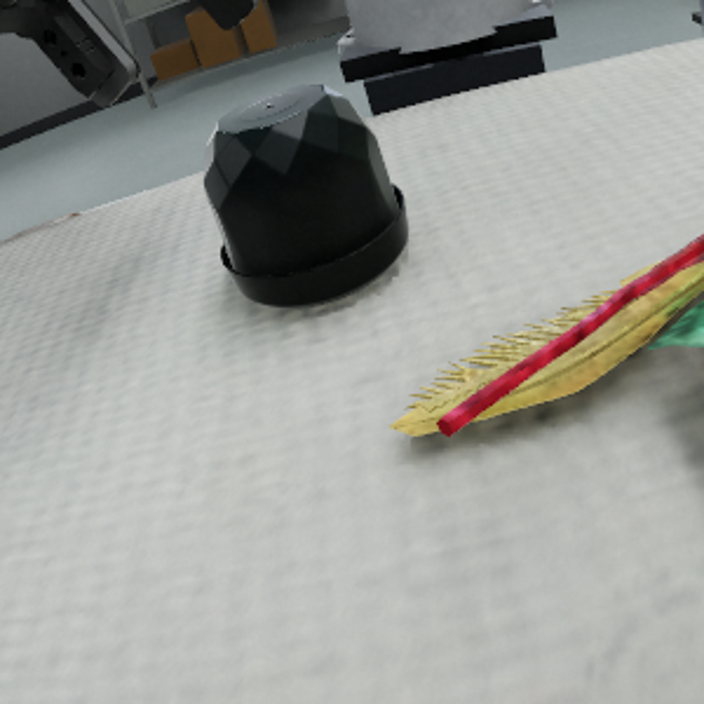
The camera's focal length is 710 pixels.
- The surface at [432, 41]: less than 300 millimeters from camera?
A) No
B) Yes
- A
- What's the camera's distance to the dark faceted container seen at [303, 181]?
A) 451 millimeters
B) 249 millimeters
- B
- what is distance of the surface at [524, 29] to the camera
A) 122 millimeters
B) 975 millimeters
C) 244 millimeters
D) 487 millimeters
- D
